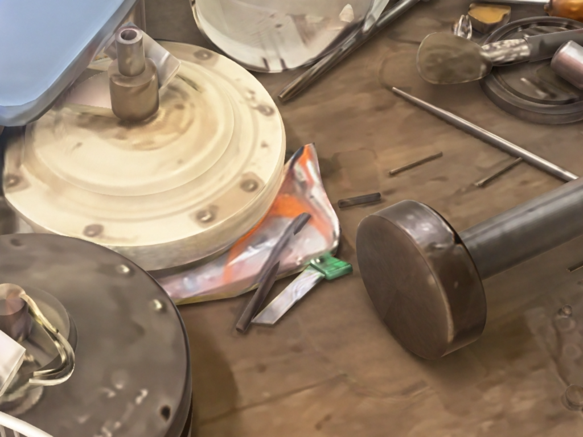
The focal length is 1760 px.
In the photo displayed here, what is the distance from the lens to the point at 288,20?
1.15 meters

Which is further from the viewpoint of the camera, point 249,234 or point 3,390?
point 249,234

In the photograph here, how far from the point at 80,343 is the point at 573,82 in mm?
375

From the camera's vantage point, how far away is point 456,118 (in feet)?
3.56

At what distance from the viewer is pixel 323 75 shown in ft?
3.67

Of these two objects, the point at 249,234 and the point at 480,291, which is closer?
the point at 480,291

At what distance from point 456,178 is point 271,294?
14.2 cm

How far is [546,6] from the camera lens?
114.5cm

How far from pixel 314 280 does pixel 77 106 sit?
169 millimetres

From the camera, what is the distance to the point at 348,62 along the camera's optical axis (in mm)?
1128

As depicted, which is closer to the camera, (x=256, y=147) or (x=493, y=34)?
(x=256, y=147)

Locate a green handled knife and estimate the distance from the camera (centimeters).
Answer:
(297,291), 99.6 centimeters

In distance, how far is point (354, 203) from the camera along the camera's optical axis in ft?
3.42

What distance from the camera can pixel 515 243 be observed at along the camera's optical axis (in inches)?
37.97

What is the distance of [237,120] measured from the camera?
1.02 metres

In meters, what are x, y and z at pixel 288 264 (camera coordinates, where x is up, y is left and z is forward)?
(-0.026, 0.002, 1.004)

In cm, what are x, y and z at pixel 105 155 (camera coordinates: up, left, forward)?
(3.5, 10.4, 98.7)

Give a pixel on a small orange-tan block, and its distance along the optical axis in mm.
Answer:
(499, 15), 1141 mm

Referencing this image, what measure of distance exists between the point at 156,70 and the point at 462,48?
0.20 metres

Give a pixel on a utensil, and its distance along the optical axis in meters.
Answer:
(435,52), 1.088 meters
